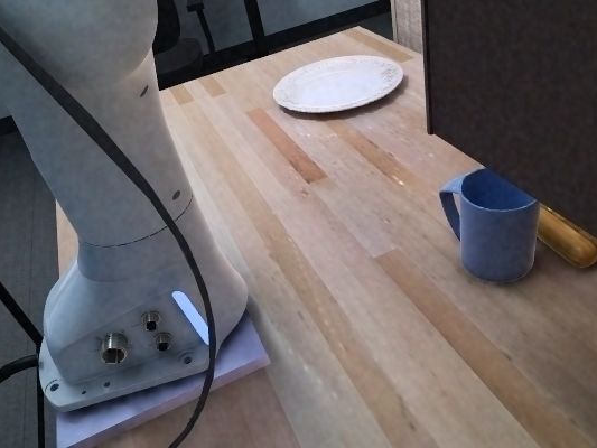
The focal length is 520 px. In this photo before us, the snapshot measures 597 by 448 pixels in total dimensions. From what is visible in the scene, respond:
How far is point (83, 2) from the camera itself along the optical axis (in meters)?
0.282

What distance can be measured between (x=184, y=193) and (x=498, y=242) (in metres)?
0.309

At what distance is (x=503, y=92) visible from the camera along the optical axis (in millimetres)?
248

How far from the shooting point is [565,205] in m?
0.238

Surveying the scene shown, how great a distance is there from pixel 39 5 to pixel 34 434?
151.8 centimetres

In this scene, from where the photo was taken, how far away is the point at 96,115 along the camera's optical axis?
35.8cm

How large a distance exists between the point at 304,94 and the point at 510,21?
817mm

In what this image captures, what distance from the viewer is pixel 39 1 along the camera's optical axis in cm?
27.4

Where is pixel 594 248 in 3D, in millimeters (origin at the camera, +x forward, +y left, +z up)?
(525, -308, -25)

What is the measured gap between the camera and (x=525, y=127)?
24.2cm

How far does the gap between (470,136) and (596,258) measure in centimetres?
33.4

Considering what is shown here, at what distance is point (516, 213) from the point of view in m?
0.484

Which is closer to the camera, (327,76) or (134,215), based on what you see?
(134,215)

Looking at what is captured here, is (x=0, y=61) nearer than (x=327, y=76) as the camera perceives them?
Yes

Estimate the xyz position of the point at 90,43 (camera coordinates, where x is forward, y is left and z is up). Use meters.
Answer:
(0.293, 0.116, 0.101)

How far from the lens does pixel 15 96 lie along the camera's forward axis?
1.118ft

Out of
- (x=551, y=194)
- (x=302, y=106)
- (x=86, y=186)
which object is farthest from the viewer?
(x=302, y=106)

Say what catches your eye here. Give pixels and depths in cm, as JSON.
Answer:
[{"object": "white plate", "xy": [347, 81], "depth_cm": 103.4}, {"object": "blue cup", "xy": [487, 254], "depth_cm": 52.5}]
